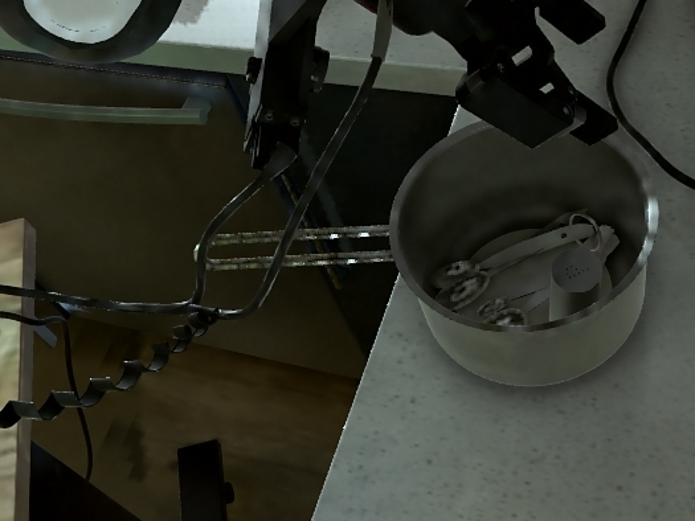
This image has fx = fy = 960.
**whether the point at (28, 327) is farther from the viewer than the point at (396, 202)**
Yes

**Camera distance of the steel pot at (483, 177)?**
The estimated depth of the steel pot at (483, 177) from the camera is 70.5 cm.

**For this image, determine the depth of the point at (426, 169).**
Relative to the camera, the point at (426, 169) sits at a depth of 66.3 cm.

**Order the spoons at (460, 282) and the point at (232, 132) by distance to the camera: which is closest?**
Between the spoons at (460, 282) and the point at (232, 132), the one more in the foreground is the spoons at (460, 282).

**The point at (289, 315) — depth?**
The point at (289, 315) has a depth from the camera of 145.2 cm.

